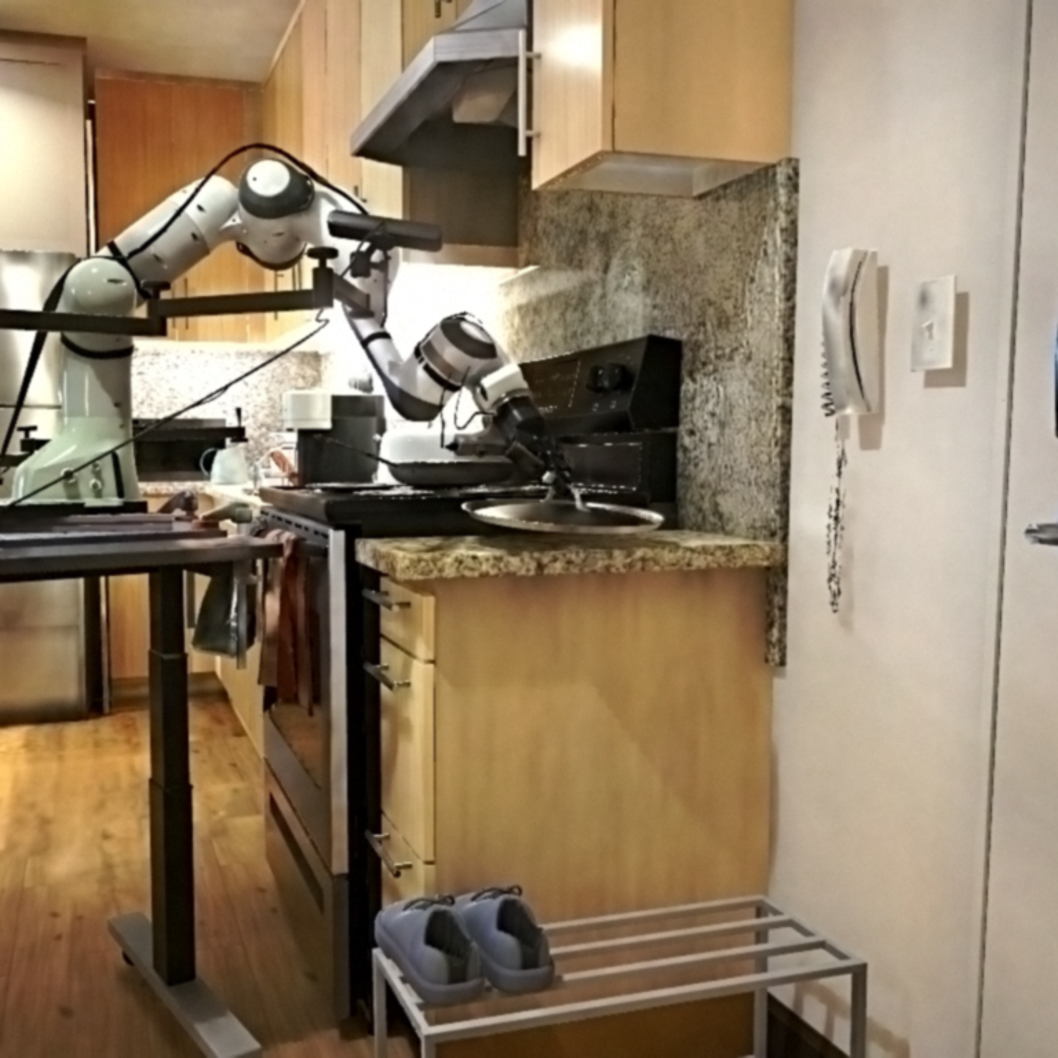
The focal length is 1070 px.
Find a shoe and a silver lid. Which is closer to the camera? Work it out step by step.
Shoe: at (447, 970), depth ≈ 132.2 cm
Silver lid: at (626, 515), depth ≈ 164.6 cm
Comparison: 132.2 < 164.6
Answer: shoe
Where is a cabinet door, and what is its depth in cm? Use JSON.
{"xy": [584, 35], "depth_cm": 160.5}
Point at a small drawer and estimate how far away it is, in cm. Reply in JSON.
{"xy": [415, 626], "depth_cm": 159.5}
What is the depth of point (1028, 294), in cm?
124.4
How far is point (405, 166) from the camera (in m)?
2.512
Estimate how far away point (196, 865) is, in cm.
264.1
